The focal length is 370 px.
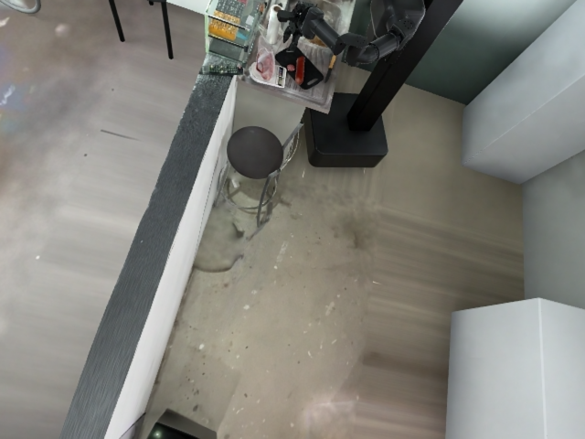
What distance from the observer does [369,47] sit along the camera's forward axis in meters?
1.708

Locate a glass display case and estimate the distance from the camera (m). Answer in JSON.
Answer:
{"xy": [231, 30], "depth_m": 1.731}

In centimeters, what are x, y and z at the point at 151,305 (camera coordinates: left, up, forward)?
(55.7, -34.0, 149.8)

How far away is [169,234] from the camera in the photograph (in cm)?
159.4

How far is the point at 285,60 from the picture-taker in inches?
85.97

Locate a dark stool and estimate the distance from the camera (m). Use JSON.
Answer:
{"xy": [250, 152], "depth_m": 2.217}

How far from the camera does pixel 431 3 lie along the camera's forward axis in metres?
1.843

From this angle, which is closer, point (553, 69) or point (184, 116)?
point (184, 116)

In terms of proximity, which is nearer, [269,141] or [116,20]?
[269,141]

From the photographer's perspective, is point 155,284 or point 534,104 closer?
point 155,284

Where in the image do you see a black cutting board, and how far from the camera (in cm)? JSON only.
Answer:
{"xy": [280, 58], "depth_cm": 218.2}

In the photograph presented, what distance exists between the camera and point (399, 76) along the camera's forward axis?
7.743 ft

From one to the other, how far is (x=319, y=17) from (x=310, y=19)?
43 millimetres

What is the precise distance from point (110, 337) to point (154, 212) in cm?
51.3

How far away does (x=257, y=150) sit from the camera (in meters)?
2.230

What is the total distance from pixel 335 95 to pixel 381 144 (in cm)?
55.0

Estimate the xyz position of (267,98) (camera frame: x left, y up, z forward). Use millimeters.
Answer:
(148, 730, 2247)

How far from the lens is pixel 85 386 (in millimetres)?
1373

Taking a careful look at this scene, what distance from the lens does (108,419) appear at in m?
1.353

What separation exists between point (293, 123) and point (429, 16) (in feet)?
3.165
